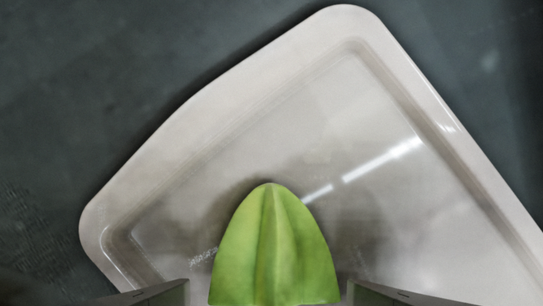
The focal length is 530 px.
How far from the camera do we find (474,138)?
219 mm

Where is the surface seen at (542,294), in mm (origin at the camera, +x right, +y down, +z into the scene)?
(118, 62, 232)

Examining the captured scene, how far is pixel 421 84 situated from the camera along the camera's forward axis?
200 mm

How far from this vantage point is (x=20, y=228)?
22.4cm

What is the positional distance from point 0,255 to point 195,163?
97 millimetres

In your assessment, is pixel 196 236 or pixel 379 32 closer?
pixel 379 32

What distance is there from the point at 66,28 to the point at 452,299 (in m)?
0.197

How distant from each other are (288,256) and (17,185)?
4.69 inches

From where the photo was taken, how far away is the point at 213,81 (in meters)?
0.199

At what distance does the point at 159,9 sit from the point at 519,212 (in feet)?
0.537

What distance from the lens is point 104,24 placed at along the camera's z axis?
0.675ft

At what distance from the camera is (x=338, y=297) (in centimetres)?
19.5

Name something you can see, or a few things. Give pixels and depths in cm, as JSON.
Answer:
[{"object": "green starfruit", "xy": [269, 246], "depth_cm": 18.9}]

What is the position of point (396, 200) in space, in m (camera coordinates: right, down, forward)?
(0.052, 0.020, 0.221)

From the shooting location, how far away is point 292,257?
192mm

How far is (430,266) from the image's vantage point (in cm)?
22.8
